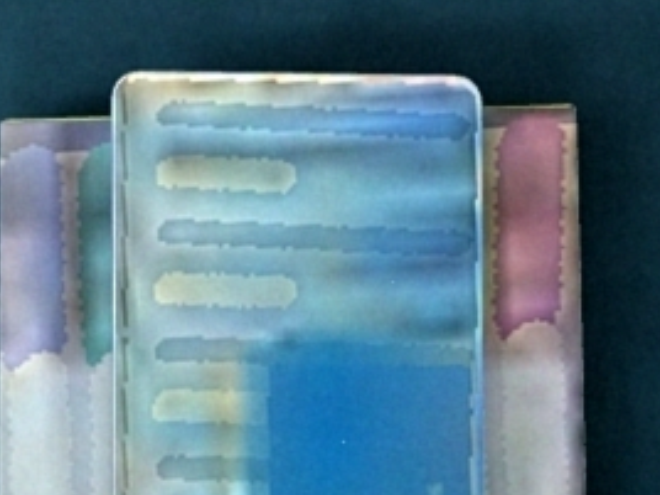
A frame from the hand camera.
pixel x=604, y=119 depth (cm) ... 25.2
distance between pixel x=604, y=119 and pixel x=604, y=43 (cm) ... 1.2
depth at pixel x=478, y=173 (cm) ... 22.4
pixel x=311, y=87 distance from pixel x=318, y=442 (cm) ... 5.1
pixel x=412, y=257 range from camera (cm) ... 22.5
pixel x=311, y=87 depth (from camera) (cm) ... 22.3
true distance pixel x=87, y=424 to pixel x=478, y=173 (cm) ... 7.1
